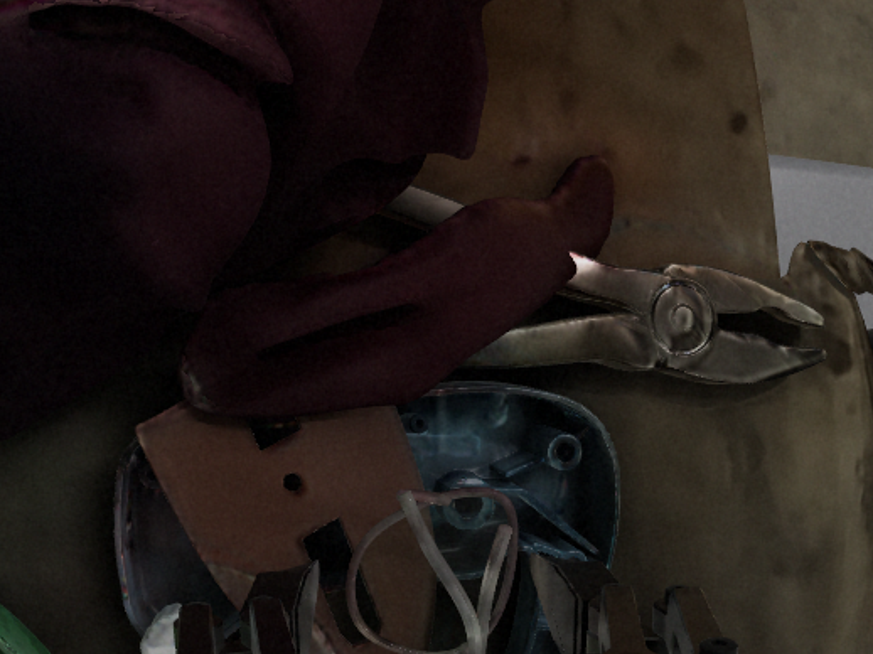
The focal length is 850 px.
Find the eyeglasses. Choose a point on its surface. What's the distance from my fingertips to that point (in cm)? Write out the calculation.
Where the fingertips would meet: at (425, 566), depth ≈ 22.6 cm
Eyeglasses: at (432, 546), depth ≈ 20.6 cm
Forward = object depth - fingertip depth = 20.6 - 22.6 = -2.0 cm
Right of the fingertips ≈ 0.1 cm
Down from the fingertips ≈ -1.2 cm
Distance = sqrt(forward^2 + right^2 + down^2) = sqrt((-2.0)^2 + 0.1^2 + (-1.2)^2) = 2.3 cm
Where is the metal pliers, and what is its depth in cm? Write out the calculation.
Location: (634, 336)
Edge pixels: (641, 370), (648, 270)
Size in pixels = sqrt((648 - 641)^2 + (370 - 270)^2) = 100 px
Physical size ≈ 3.5 cm
Distance = focal length * physical size / size in pixels = 850 * 3.5 / 100 = 29.8 cm
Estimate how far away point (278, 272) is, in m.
0.28
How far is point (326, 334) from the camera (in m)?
0.25
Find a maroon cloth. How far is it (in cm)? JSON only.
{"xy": [312, 49], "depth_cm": 16.7}
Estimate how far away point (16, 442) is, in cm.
25.9
